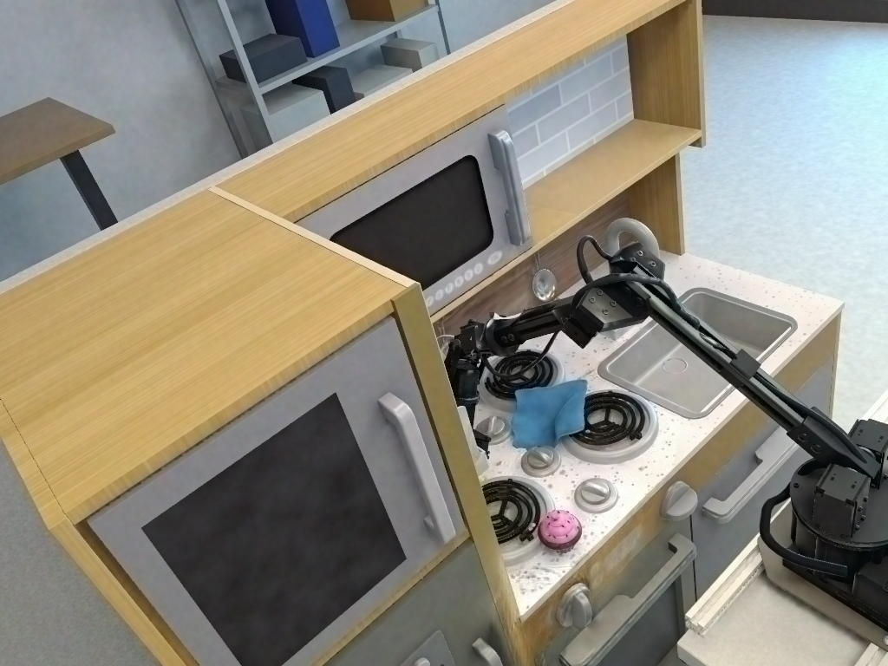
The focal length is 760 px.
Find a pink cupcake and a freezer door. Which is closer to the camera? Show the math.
Pink cupcake: pixel (564, 525), depth ≈ 87.3 cm
Freezer door: pixel (197, 537), depth ≈ 53.4 cm
Depths: 53.4 < 87.3
Closer to the camera: freezer door
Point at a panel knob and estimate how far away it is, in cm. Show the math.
Pixel: (673, 509)
Endpoints: (668, 520), (691, 489)
Span in pixels = √((691 - 668)² + (520 - 489)²) = 39 px
Actual span ≈ 5.3 cm
Distance from the camera = focal length · actual span / span in pixels = 760 · 5.3 / 39 = 103.3 cm
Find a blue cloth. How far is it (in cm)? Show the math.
Pixel: (560, 401)
Endpoints: (512, 419), (583, 412)
Span in pixels = √((583 - 512)² + (419 - 412)²) = 71 px
Actual span ≈ 10.3 cm
Distance from the camera = focal length · actual span / span in pixels = 760 · 10.3 / 71 = 110.3 cm
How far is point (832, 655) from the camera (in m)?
0.667
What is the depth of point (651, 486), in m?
0.945
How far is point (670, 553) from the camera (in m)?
1.047
